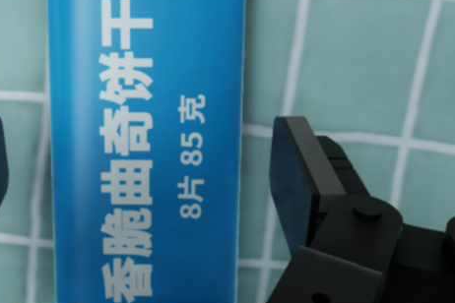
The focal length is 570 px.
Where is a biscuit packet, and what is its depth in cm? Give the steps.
Position in the image: (118, 1)
Endpoints: (49, 104), (242, 105)
Size in the image = √((242 - 49)² + (105 - 104)²) = 193 px
Real size ≈ 5.1 cm
Distance = focal length × real size / size in the image = 570 × 5.1 / 193 = 15.1 cm
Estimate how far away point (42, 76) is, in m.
0.184
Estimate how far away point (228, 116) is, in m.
0.150
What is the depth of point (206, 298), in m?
0.158
